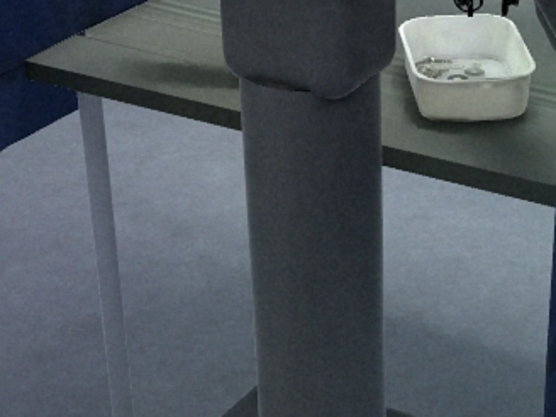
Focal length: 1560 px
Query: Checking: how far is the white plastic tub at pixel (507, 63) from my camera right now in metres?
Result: 2.18
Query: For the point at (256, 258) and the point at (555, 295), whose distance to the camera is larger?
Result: point at (256, 258)
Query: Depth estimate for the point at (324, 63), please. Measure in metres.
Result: 1.75
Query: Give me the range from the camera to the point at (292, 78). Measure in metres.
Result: 1.78
